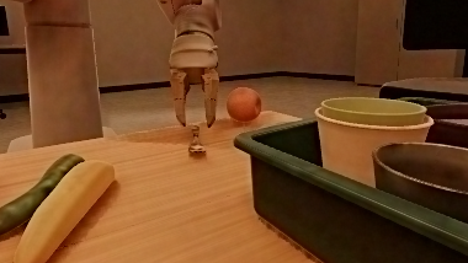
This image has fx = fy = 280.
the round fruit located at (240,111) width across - 0.073 m
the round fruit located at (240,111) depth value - 0.565 m
